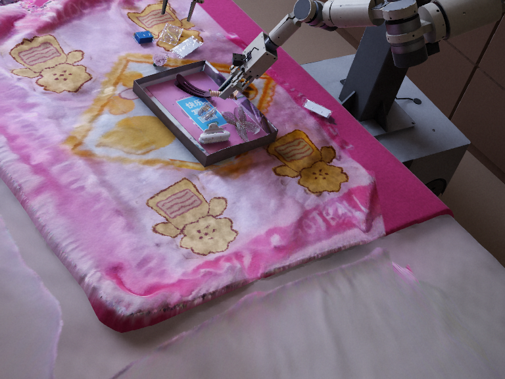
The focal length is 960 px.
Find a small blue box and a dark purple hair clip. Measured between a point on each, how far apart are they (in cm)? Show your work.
Small blue box: at (146, 38), depth ≈ 262.5 cm
Dark purple hair clip: at (180, 83), depth ≈ 250.4 cm
Offset across the image ≈ 16.9 cm
Depth offset = 262.5 − 250.4 = 12.1 cm
Total distance = √(offset across the image² + depth offset²) = √(16.9² + 12.1²) = 20.8 cm
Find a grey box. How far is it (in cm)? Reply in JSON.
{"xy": [250, 112], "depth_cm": 250.6}
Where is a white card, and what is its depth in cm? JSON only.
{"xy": [191, 45], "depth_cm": 265.4}
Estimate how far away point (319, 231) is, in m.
2.271
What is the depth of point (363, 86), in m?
2.901
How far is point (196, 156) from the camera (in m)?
2.342
